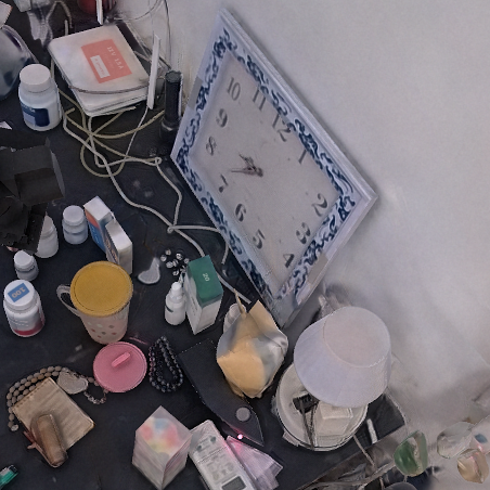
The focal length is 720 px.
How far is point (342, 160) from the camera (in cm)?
90.4
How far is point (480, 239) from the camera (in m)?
0.752
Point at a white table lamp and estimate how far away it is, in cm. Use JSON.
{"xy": [325, 371], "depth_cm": 85.7}
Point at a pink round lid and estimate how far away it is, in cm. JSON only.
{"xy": [116, 370], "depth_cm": 101.6}
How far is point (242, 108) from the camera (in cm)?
107.3
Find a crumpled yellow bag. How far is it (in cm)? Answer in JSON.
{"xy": [260, 358], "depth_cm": 97.8}
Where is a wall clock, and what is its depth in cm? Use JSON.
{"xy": [257, 204], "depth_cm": 110.2}
